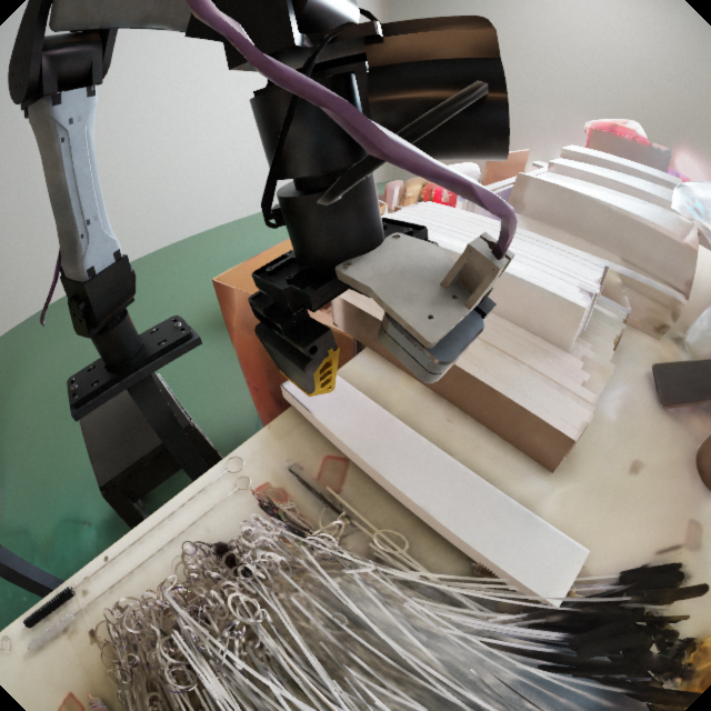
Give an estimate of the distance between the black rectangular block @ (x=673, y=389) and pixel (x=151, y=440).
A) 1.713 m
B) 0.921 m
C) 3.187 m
B
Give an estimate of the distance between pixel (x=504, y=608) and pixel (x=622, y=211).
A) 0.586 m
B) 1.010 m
A
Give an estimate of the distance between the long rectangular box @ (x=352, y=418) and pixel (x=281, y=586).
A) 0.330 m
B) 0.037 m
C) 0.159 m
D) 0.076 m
C
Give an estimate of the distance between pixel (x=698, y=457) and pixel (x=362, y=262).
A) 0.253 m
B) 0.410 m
B
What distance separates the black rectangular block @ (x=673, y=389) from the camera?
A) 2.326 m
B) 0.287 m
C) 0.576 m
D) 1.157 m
B
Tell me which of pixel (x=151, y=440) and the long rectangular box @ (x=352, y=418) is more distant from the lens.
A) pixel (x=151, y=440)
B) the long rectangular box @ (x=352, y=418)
A
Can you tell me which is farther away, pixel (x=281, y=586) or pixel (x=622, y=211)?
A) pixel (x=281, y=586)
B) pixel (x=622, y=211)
B
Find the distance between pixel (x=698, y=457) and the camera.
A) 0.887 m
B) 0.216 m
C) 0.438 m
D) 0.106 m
B
